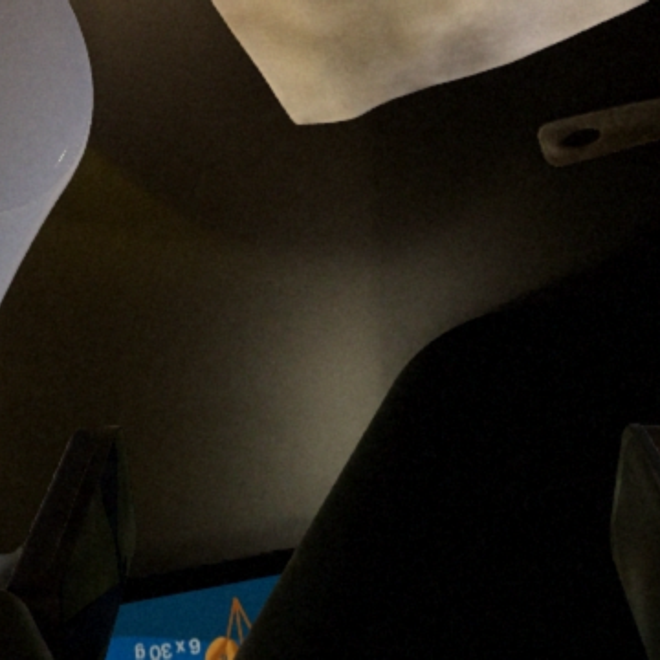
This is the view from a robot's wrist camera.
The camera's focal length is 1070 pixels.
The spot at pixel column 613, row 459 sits 14.0 in from the camera.
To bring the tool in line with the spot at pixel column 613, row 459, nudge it right.
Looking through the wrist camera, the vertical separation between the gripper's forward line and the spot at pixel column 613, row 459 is 4.2 in down.
